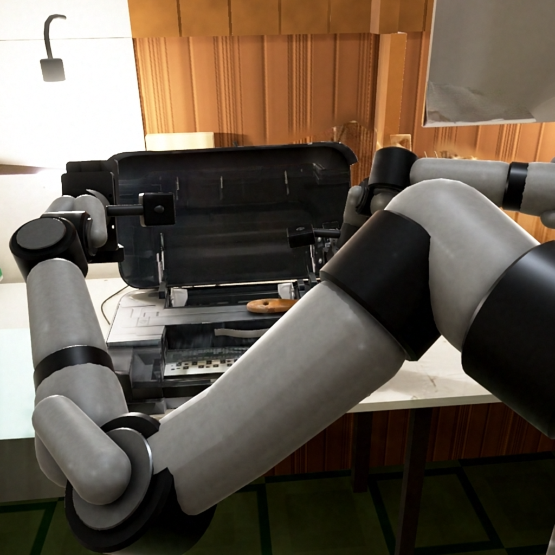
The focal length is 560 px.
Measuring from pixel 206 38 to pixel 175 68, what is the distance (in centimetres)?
8.8

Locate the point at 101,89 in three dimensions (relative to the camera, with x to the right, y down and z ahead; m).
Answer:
(-0.361, -0.385, 1.149)

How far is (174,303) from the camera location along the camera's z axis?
3.297 ft

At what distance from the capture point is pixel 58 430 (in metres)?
0.375

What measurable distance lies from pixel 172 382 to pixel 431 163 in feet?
1.657

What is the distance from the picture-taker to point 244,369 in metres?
0.357

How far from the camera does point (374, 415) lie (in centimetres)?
161.3

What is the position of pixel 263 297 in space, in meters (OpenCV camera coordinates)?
(-0.027, 0.038, 1.042)

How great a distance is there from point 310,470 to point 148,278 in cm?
93.1

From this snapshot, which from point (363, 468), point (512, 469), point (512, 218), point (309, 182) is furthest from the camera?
point (512, 469)

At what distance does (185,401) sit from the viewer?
0.886 meters

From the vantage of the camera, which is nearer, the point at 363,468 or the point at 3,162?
the point at 3,162

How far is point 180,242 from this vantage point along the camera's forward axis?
3.398ft

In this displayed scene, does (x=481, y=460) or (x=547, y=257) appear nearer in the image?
(x=547, y=257)

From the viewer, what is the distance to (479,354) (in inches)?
11.96

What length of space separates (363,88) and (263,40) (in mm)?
237

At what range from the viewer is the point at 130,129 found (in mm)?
1189

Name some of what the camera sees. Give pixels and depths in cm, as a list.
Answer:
- orange handled paint brush (280, 307): 93.7 cm
